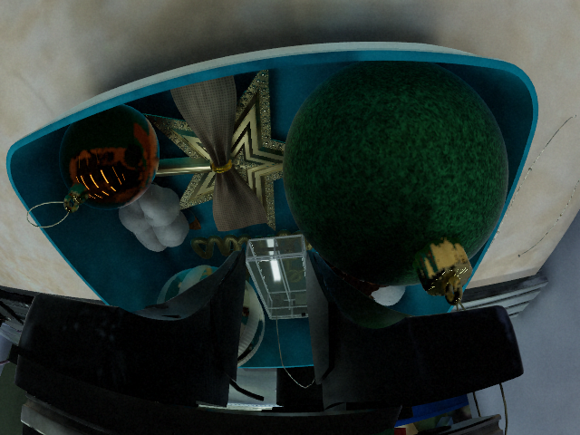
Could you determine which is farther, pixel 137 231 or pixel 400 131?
pixel 137 231

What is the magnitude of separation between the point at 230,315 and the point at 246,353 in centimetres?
5.7

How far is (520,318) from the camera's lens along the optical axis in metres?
0.285

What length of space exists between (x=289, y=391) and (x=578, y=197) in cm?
31.1

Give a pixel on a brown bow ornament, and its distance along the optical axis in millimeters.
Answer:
(202, 106), 102 millimeters

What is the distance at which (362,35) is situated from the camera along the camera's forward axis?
94 millimetres

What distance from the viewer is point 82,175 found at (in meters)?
0.081

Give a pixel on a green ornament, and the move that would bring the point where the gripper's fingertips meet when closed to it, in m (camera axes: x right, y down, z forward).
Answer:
(396, 211), offset (0.030, -0.017, -0.085)

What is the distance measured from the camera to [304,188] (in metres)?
0.071

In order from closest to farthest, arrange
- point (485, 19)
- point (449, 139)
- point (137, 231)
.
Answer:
point (449, 139) → point (485, 19) → point (137, 231)

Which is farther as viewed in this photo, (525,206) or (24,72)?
(525,206)

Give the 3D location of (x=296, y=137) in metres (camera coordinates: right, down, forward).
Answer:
(0.002, -0.022, 0.074)

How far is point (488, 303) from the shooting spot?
0.260 m

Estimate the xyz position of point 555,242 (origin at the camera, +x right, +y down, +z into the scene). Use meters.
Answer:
(0.260, 0.024, 0.186)

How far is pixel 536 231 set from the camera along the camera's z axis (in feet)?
0.570

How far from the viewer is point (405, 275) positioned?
68 mm

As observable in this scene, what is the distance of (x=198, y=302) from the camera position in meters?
0.079

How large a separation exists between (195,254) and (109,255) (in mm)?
62

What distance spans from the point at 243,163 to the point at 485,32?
130mm

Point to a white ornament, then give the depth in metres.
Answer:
[147,222], 0.135 metres

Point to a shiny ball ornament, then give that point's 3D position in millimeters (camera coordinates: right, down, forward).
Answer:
(124, 159), at (-60, -21, 87)
